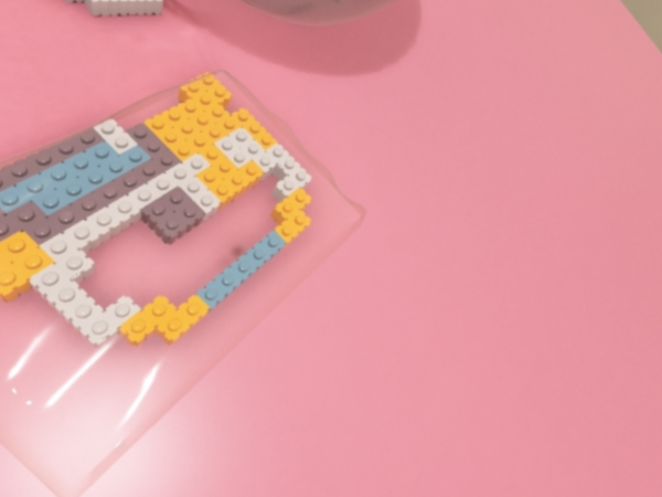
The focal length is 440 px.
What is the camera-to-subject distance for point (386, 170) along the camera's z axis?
0.573 ft

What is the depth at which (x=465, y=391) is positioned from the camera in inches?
5.98

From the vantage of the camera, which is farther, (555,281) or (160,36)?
(555,281)

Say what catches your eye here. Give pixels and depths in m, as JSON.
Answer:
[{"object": "toy brick strip", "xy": [104, 0], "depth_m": 0.142}]

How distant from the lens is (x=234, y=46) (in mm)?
166

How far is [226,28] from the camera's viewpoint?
0.168m

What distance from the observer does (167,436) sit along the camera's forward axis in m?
0.111

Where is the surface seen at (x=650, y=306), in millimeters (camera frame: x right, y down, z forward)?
(158, 29, 215)

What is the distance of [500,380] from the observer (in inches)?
6.30

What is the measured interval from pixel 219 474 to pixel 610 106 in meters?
0.302

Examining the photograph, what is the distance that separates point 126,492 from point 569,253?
0.642 feet

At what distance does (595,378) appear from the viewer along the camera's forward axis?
7.11 inches

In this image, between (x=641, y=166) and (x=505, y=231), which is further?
(x=641, y=166)

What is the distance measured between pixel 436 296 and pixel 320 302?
4.7 cm

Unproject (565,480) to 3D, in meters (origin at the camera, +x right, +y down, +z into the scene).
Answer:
(0.084, 0.082, 0.156)

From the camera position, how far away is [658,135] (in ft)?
0.948

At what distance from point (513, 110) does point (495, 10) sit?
7.7cm

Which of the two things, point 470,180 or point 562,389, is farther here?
point 470,180
